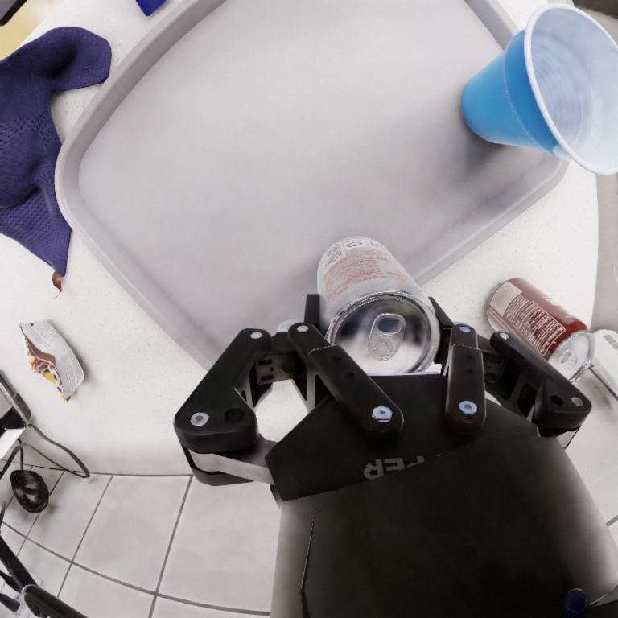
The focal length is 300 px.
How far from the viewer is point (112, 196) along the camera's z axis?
21.9 cm

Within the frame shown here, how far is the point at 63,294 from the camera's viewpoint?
0.877 feet

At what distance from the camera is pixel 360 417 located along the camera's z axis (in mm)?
74

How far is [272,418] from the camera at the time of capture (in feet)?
1.084

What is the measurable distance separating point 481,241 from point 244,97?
215 mm

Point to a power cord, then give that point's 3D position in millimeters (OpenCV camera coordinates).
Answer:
[56, 444], at (-473, 254, 391)

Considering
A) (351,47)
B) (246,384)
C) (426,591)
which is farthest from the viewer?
(351,47)

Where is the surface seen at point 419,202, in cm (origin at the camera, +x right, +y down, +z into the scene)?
(8.7, -8.3, 21.8)

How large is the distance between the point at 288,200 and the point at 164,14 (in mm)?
209

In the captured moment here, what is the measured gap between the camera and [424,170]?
8.12 inches

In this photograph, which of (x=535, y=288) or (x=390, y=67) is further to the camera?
(x=535, y=288)

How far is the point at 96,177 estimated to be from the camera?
8.26 inches

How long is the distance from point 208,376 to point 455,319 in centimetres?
24.4

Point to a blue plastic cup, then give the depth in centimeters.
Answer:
(519, 96), 9.7 centimeters

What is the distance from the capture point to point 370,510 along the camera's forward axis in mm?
37

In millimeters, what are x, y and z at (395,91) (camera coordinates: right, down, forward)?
(64, -161, 179)

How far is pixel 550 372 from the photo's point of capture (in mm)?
89

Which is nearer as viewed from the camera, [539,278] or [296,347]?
[296,347]

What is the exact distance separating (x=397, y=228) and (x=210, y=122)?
16.8cm
